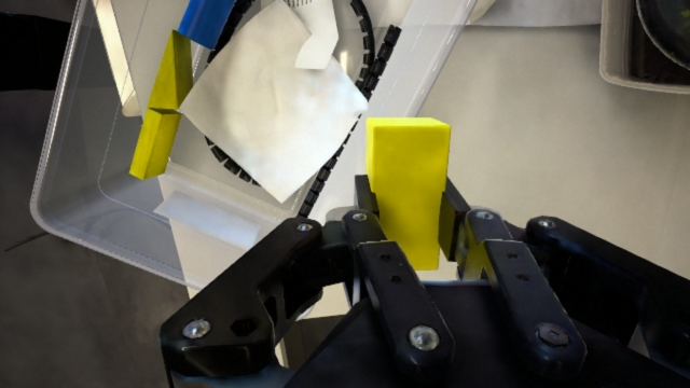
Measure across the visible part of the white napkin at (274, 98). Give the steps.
Real size ≈ 12.4 cm
Endpoints: (223, 47), (332, 156)
Size in pixels = sqrt((332 - 223)^2 + (156 - 47)^2) = 154 px
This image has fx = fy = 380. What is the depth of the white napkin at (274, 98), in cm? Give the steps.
Distance = focal length * real size / size in pixels = 380 * 12.4 / 154 = 30.6 cm
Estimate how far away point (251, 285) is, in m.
0.094
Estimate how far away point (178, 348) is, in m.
0.076
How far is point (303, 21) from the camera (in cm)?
31.6
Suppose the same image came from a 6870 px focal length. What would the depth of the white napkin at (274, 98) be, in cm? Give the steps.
Distance = focal length * real size / size in pixels = 6870 * 12.4 / 154 = 553.2 cm
